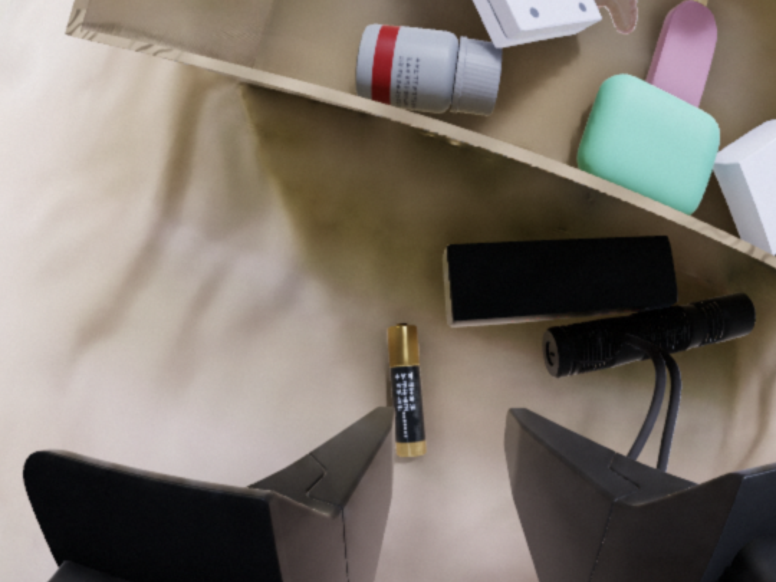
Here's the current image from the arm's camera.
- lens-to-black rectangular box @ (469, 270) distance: 149mm
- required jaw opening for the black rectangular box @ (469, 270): 27mm
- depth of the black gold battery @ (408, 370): 149mm
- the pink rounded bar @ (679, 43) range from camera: 148mm
